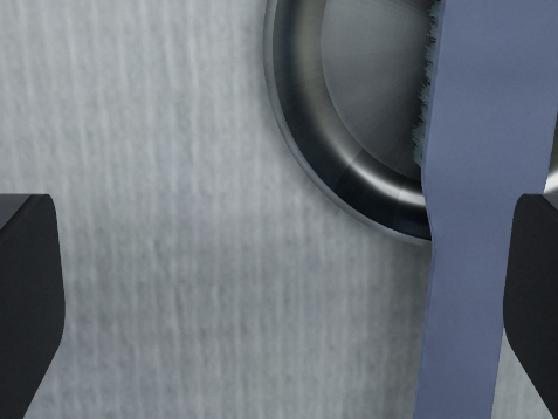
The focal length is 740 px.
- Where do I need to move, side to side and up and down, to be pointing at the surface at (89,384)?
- left by 7.0 cm, then down by 12.6 cm
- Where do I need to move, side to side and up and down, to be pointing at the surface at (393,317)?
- right by 4.6 cm, then down by 9.7 cm
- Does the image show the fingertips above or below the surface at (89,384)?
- above
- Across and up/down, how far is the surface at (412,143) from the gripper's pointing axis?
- right by 4.8 cm, then down by 2.8 cm
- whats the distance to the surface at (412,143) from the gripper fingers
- 16.4 cm
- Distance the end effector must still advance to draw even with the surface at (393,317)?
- 15.5 cm
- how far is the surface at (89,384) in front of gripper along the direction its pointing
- 15.4 cm
